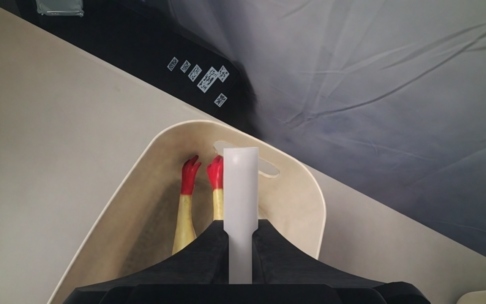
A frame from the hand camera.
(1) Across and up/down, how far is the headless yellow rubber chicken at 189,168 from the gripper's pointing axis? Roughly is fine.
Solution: left: 0.06 m, down: 0.03 m
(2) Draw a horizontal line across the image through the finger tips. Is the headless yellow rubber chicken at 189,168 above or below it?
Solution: above
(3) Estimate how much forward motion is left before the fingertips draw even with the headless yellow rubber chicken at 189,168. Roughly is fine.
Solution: roughly 0.23 m
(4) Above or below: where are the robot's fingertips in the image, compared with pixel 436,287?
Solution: above
